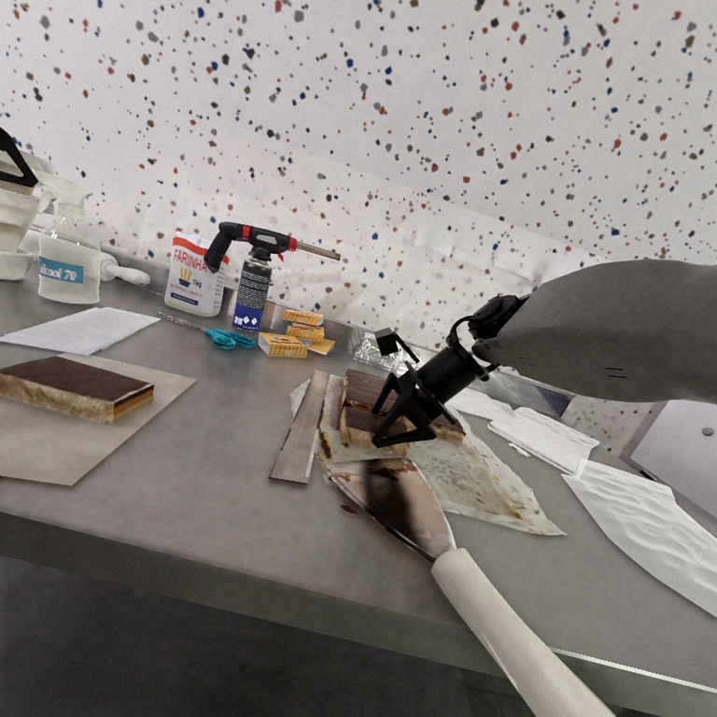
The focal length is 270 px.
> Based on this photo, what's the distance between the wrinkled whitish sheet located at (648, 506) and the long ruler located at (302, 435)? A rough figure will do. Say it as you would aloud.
fifty-seven centimetres
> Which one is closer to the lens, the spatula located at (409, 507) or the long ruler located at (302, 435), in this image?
the spatula
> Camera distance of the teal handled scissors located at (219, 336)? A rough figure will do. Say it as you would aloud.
fifty-six centimetres
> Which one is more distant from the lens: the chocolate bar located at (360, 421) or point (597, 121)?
point (597, 121)
